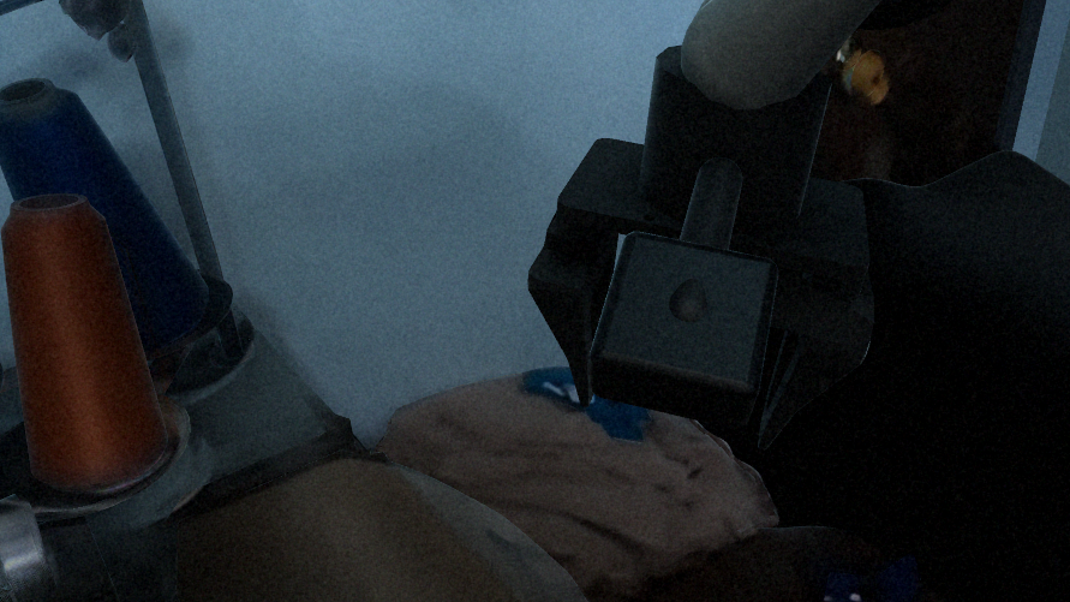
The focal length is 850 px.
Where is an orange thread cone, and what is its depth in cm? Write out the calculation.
Pixel: (58, 237)
Edge pixels: (62, 193), (104, 489)
Size in the image = sqrt((104 - 62)^2 + (489 - 193)^2) = 299 px
Real size: about 18.1 cm
Depth = focal length * real size / size in the image = 850 * 18.1 / 299 = 51.5 cm
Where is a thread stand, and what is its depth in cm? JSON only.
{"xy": [97, 0], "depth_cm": 60.1}
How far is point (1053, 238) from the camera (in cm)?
126.6
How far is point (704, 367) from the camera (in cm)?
20.2
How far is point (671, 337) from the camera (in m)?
0.207
